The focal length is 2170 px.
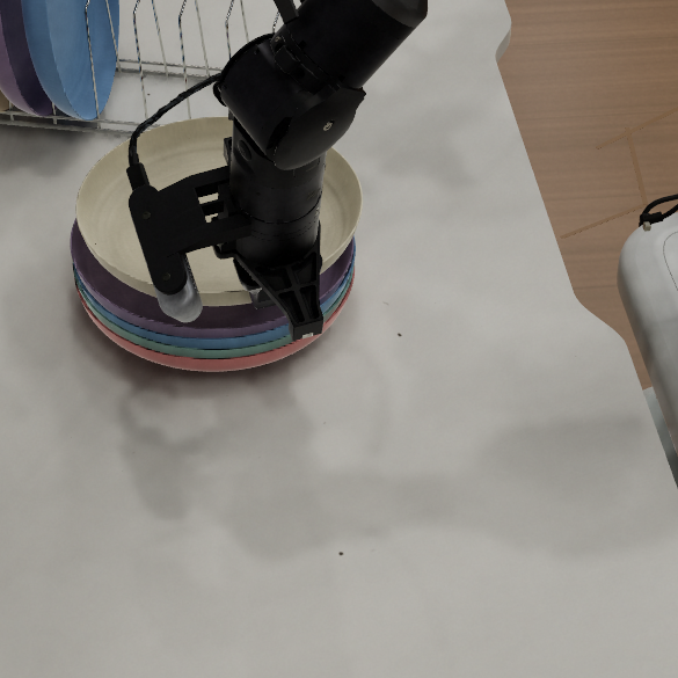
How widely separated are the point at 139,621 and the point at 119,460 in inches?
5.58

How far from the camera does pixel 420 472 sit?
1.437 m

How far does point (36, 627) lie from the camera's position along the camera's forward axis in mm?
1329

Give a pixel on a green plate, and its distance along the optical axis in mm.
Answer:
(245,351), 1474 mm

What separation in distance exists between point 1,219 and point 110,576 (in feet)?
1.226

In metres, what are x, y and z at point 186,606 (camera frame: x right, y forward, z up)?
(-0.095, 1.344, -0.166)

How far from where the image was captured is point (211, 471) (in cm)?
143.4

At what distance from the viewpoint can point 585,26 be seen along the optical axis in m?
3.202

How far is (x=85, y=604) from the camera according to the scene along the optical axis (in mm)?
1344

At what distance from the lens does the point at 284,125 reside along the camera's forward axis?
1224mm

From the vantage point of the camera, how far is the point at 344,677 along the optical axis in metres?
1.305

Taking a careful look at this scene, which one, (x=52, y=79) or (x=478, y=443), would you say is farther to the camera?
(x=52, y=79)

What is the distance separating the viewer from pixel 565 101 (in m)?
3.056

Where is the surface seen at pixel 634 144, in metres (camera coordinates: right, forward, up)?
(0.407, 2.984, 0.268)

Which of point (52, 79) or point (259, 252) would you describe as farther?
point (52, 79)

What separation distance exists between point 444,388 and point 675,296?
0.608 metres

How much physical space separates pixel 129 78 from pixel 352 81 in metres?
0.580

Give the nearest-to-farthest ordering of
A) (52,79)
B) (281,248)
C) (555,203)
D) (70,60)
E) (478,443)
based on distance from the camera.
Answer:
(281,248), (478,443), (52,79), (70,60), (555,203)

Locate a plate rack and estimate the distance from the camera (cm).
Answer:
(179, 65), 176.2 cm

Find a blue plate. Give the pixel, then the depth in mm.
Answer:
[166,339], 1467 mm
